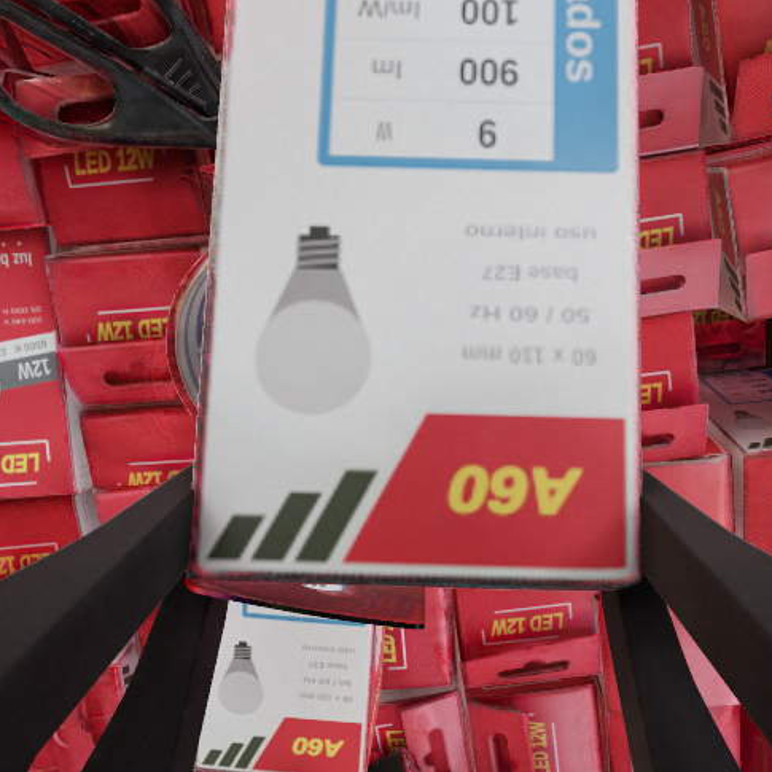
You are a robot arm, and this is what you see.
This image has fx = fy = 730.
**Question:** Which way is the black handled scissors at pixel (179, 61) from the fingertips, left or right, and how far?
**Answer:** left by 7.8 cm

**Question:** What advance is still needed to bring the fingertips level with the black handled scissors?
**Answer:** roughly 16.8 cm

